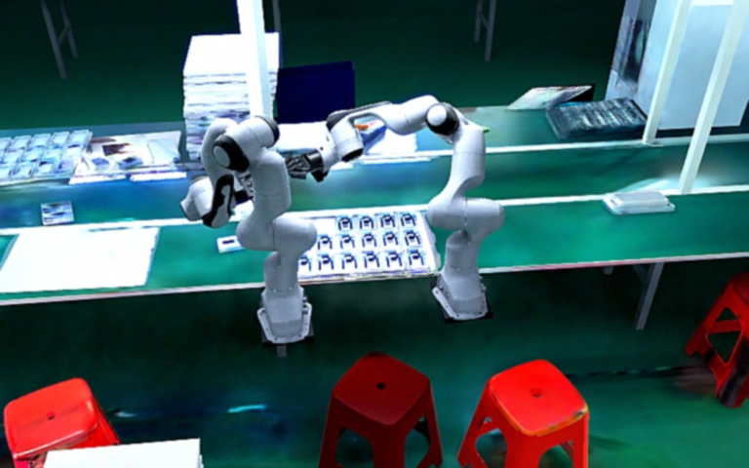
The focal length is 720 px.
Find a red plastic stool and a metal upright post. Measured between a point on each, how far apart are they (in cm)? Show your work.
Red plastic stool: pixel (513, 398), depth ≈ 261.6 cm
Metal upright post: pixel (249, 43), depth ≈ 250.8 cm
Gap across the image ≈ 157.4 cm
Depth gap = 261.6 - 250.8 = 10.8 cm
Straight-line distance = √(gap across the image² + depth gap²) = √(157.4² + 10.8²) = 157.8 cm
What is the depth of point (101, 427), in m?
2.553
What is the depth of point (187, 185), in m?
3.185
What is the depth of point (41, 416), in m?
2.546
